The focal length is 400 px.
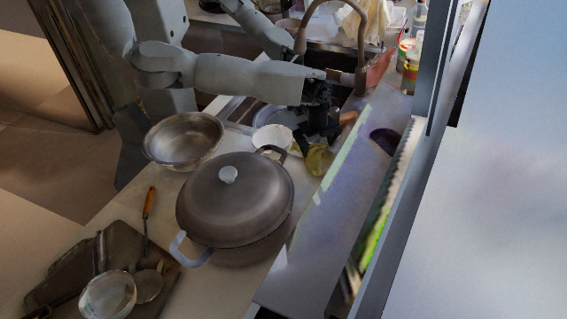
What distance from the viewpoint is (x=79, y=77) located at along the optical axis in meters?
2.56

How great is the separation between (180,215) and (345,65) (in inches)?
43.16

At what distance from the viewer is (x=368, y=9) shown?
1.55m

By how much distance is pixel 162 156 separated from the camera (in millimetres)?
1322

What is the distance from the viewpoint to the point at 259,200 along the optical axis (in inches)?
38.01

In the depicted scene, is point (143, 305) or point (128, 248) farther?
point (128, 248)

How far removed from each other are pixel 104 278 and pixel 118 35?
0.60 m

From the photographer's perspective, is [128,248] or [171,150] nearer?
[128,248]

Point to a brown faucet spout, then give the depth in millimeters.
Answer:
(299, 50), 1358 millimeters

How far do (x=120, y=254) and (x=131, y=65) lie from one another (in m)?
0.49

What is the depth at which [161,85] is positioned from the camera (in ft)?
3.42

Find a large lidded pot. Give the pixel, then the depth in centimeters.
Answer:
[228,212], 95.0 centimeters

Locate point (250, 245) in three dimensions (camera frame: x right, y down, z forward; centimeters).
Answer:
(-7.9, 20.6, 96.1)

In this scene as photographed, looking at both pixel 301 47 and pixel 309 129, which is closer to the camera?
pixel 309 129

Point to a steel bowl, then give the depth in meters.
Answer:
(178,139), 1.380 meters

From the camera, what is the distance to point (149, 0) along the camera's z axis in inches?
53.41

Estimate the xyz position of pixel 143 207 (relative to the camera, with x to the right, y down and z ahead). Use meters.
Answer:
(-0.400, 0.139, 1.157)

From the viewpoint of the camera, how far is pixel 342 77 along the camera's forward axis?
149.4 centimetres

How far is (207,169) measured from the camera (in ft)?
3.46

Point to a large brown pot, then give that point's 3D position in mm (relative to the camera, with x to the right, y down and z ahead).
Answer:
(260, 248), at (-57, 218, 985)

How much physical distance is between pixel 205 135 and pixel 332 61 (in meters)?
0.74
